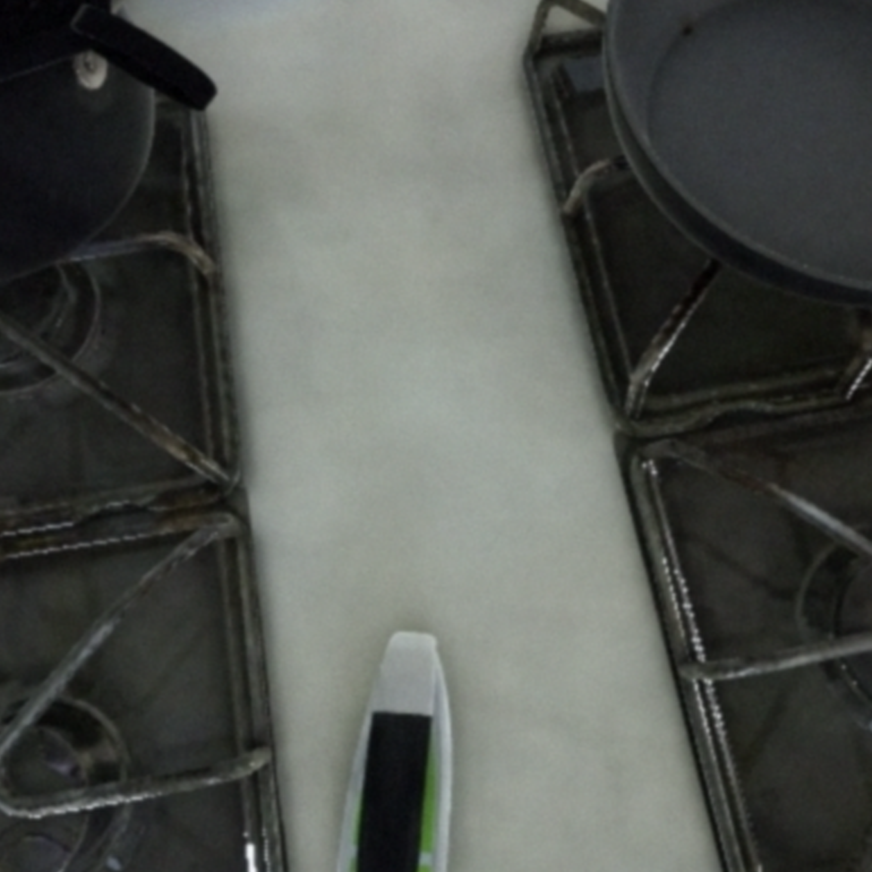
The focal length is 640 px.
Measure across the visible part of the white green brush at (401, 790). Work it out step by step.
True size ≈ 3.7 cm
Endpoints: (349, 786), (450, 794)
Size in pixels = √((450 - 349)² + (794 - 786)²) = 101 px
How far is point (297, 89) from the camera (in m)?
0.343
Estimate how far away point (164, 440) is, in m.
0.256
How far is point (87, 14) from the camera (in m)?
0.174
